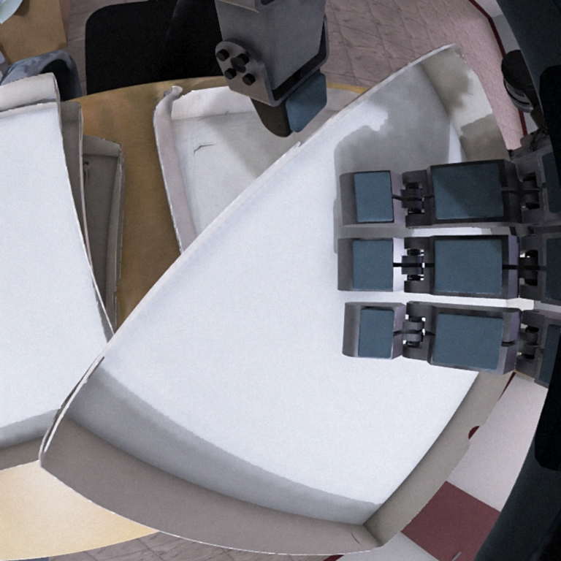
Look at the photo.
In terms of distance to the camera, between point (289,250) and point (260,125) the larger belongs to point (260,125).
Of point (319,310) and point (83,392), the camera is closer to point (83,392).
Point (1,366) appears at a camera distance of 18.9 centimetres.
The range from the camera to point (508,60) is 25.2 centimetres.
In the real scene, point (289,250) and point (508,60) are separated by 47.9 centimetres, point to point.
